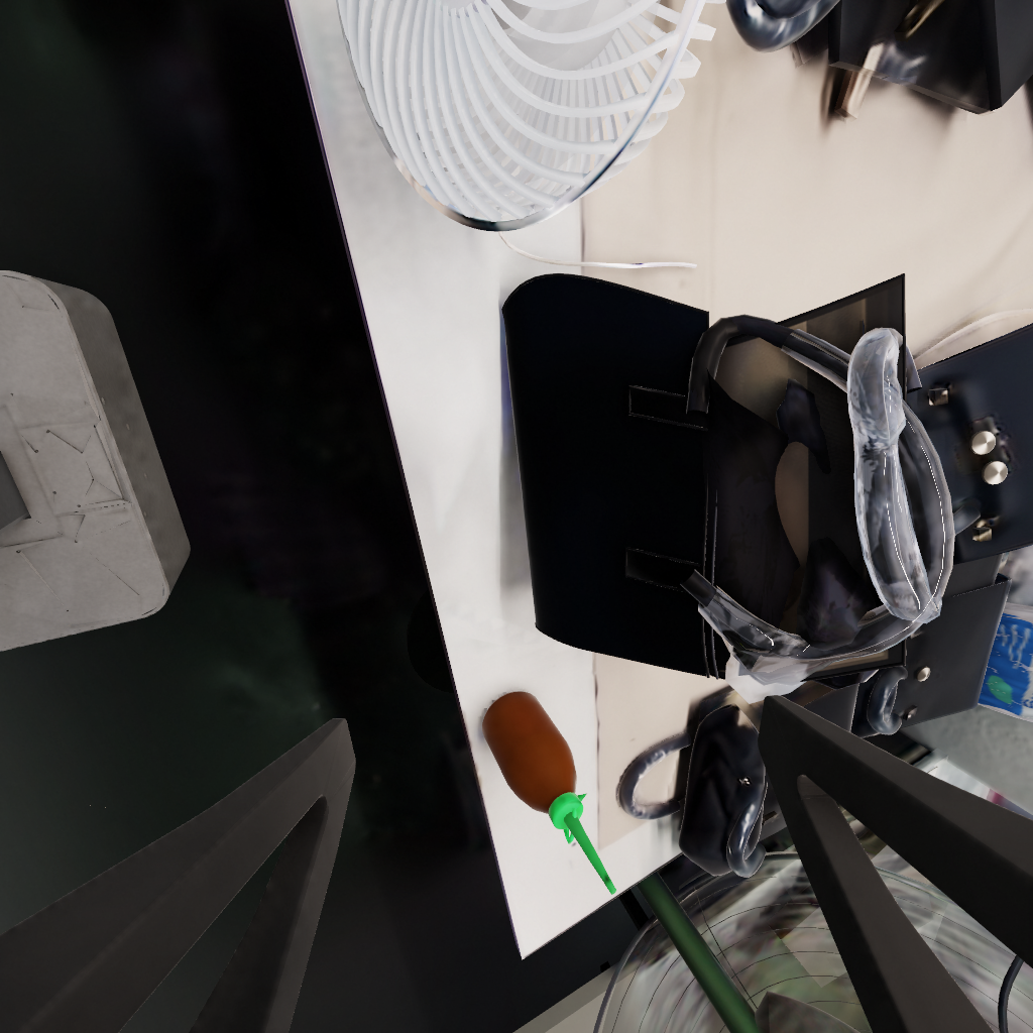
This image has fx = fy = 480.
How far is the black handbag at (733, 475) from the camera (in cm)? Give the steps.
Real size: about 22.7 cm
Endpoints: (717, 320), (757, 700)
Apparent size = sqrt((757 - 717)^2 + (700 - 320)^2) = 382 px
Distance = focal length * real size / apparent size = 480 * 22.7 / 382 = 28.5 cm
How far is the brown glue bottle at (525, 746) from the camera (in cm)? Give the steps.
Real size: about 10.2 cm
Endpoints: (494, 701), (559, 795)
Apparent size = sqrt((559 - 494)^2 + (795 - 701)^2) = 114 px
Distance = focal length * real size / apparent size = 480 * 10.2 / 114 = 42.9 cm
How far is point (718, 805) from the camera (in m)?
0.570
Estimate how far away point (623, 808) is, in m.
0.578
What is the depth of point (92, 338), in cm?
69.1
